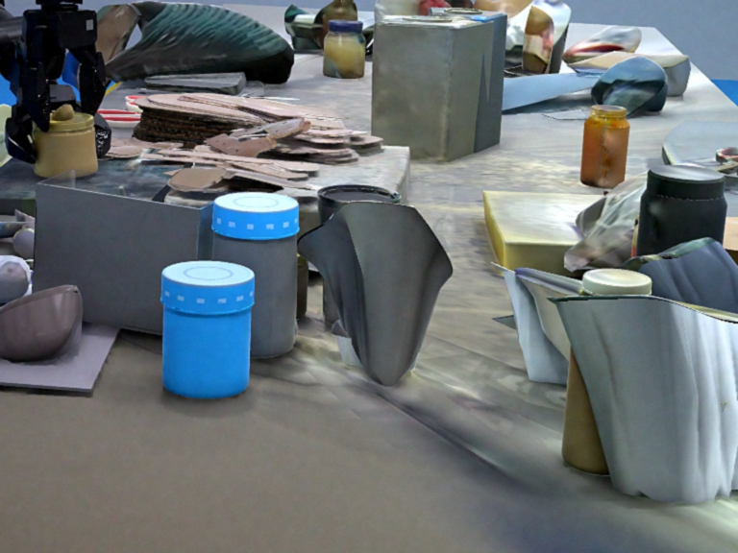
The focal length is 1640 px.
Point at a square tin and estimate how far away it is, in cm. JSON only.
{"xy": [404, 105], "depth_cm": 265.1}
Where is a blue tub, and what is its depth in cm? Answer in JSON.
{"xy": [209, 352], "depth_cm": 152.6}
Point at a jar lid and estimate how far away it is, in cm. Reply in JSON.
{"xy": [59, 117], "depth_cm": 224.0}
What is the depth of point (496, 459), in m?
1.432
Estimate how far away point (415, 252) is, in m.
1.552
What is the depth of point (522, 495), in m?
1.357
